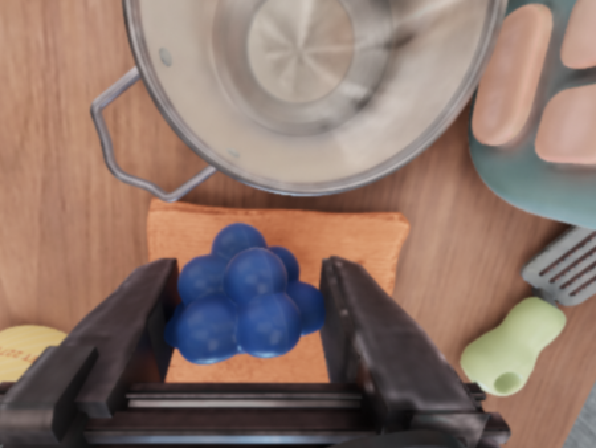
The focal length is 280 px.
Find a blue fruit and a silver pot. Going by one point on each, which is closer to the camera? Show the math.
Blue fruit: pixel (236, 294), depth ≈ 7.1 cm
Silver pot: pixel (249, 102), depth ≈ 10.3 cm
Compare the depths: 7.1 < 10.3
Answer: blue fruit
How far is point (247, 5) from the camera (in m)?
0.096
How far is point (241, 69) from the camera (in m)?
0.101
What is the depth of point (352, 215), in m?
0.111
